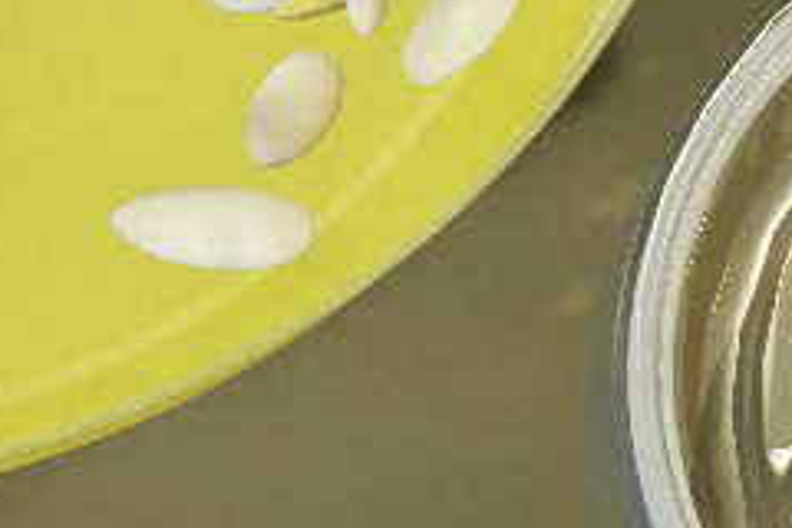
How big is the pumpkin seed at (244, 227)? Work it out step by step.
Real size ≈ 1.9 cm
Endpoints: (113, 227), (316, 227)
Apparent size = 316 − 113 = 203 px
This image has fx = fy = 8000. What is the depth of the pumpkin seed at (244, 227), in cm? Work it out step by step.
Distance = focal length × real size / apparent size = 8000 × 1.9 / 203 = 74.9 cm
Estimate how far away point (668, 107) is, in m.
0.76
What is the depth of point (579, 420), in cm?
74.5
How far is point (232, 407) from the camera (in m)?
0.74
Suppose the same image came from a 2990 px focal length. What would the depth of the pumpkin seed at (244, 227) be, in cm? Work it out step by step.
Distance = focal length × real size / apparent size = 2990 × 1.9 / 203 = 28.0 cm
